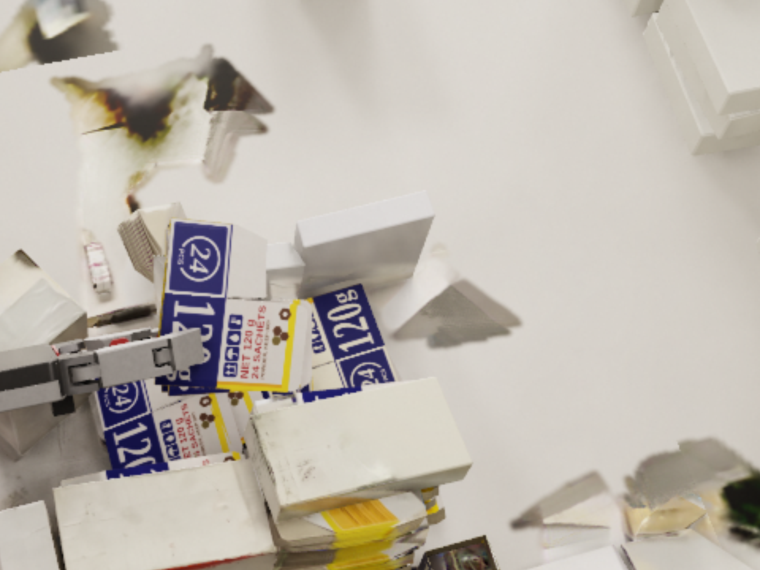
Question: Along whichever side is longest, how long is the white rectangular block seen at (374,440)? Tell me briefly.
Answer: Around 0.8 feet, longest side.

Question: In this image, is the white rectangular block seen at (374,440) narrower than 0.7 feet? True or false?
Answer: True.

